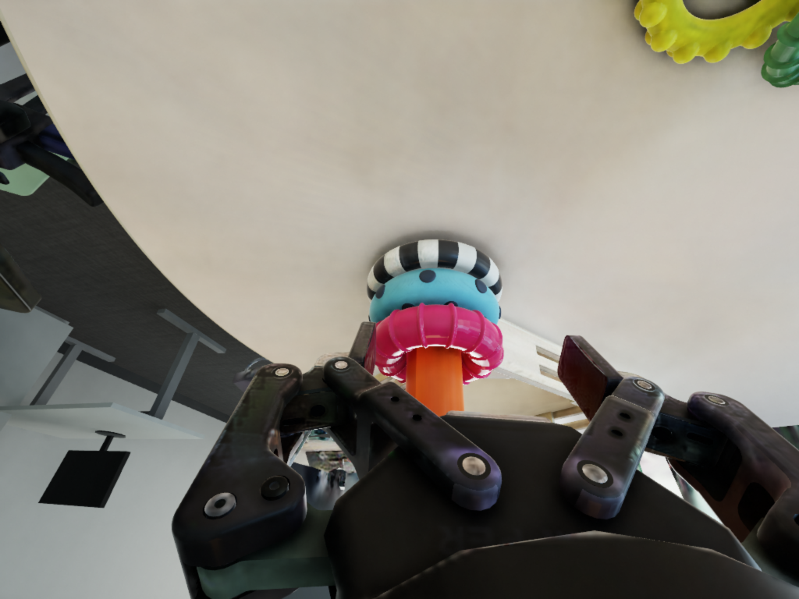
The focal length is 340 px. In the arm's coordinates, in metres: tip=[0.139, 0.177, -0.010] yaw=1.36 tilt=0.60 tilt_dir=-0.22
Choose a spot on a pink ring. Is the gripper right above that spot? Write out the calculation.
Pink ring: pixel (483, 358)
Spot straight below the gripper: (458, 212)
Error right in the image ≈ 0.021 m
Error up in the image ≈ -0.053 m
Image right, in the arm's axes = (cos(yaw), sin(yaw)) = (cos(1.36), sin(1.36)) = (0.209, 0.978)
Image up, in the arm's axes = (-sin(yaw), cos(yaw)) = (-0.978, 0.209)
Move = error right × image right + error up × image up = 0.021 × (0.209, 0.978) + (-0.053) × (-0.978, 0.209) = (0.056, 0.009) m
Goal = tip + move = (0.139, 0.177) + (0.056, 0.009) = (0.195, 0.186) m
Length of the move = √(0.056² + 0.009²) = 0.057 m
Lined up (within 0.02 m)? 0.057 ≥ 0.02, so no
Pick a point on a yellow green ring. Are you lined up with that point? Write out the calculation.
Yellow green ring: pixel (671, 26)
Spot straight below the gripper: (458, 212)
Error right in the image ≈ 0.066 m
Error up in the image ≈ 0.104 m
Image right, in the arm's axes = (cos(yaw), sin(yaw)) = (cos(1.36), sin(1.36)) = (0.209, 0.978)
Image up, in the arm's axes = (-sin(yaw), cos(yaw)) = (-0.978, 0.209)
Move = error right × image right + error up × image up = 0.066 × (0.209, 0.978) + 0.104 × (-0.978, 0.209) = (-0.088, 0.086) m
Goal = tip + move = (0.139, 0.177) + (-0.088, 0.086) = (0.051, 0.263) m
Length of the move = √((-0.088)² + 0.086²) = 0.123 m
Lined up (within 0.02 m)? 0.123 ≥ 0.02, so no
